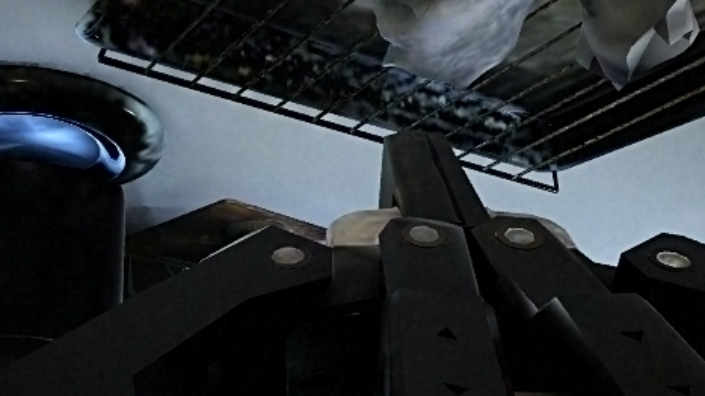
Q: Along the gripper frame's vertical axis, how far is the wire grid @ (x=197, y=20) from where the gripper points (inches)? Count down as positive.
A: 1.2
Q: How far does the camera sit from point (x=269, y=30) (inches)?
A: 17.6
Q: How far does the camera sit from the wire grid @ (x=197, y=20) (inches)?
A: 15.1
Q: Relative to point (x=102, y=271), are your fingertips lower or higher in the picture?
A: higher
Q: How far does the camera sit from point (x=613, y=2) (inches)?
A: 12.2
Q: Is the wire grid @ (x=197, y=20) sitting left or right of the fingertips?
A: left
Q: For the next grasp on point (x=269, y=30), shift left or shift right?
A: left
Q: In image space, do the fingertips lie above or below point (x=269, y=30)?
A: below
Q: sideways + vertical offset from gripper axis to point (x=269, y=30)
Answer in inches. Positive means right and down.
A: [-0.4, 2.1]
